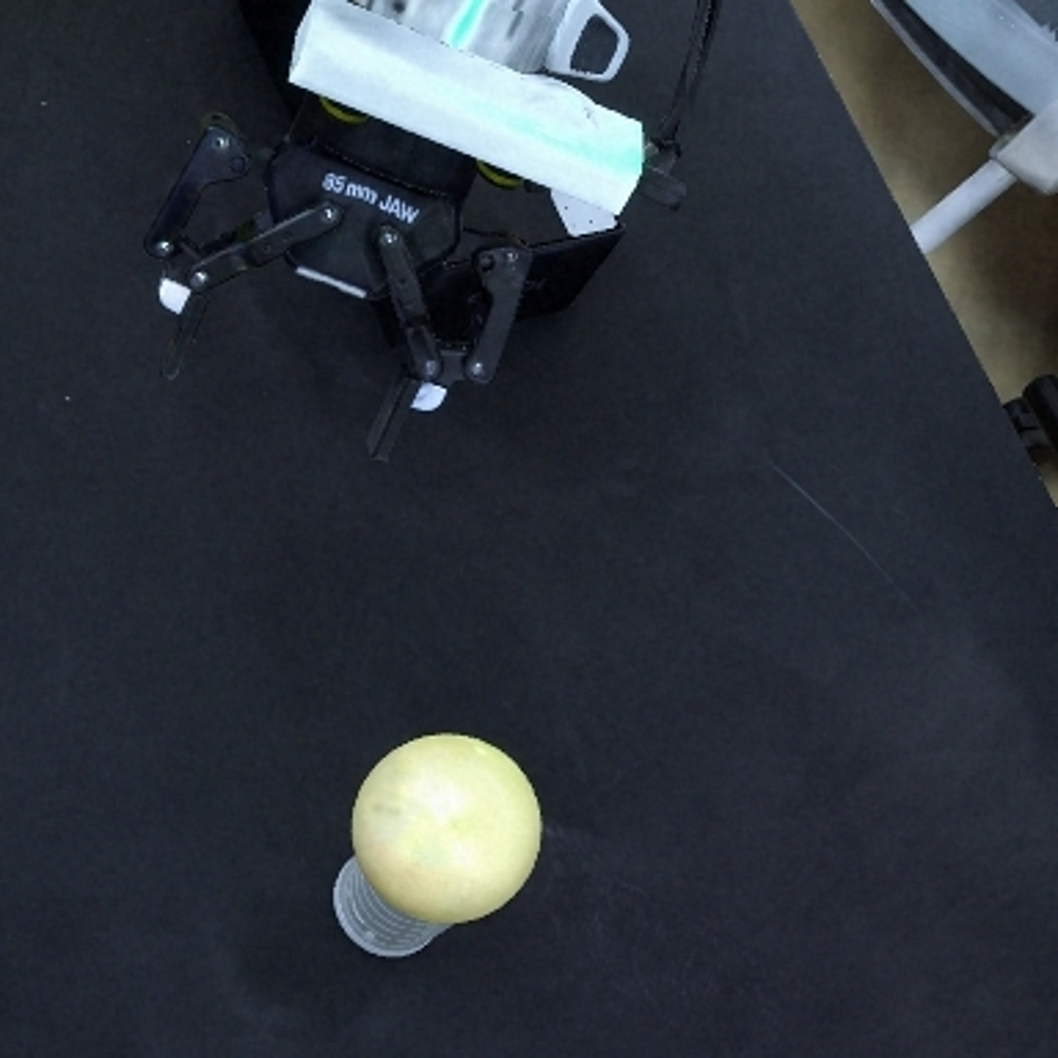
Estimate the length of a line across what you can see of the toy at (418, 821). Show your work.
Actual size ≈ 7.0 cm
Endpoints: (385, 757), (469, 919)
Apparent size = √((469 - 385)² + (919 - 757)²) = 182 px
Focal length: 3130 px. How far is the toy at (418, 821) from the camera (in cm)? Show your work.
Distance from the camera = focal length × actual size / apparent size = 3130 × 7.0 / 182 = 120.4 cm
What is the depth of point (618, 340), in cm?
152.9
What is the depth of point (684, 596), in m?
1.476
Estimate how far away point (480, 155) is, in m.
1.138
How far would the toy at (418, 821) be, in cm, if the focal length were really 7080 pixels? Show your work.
Distance from the camera = focal length × actual size / apparent size = 7080 × 7.0 / 182 = 272.3 cm
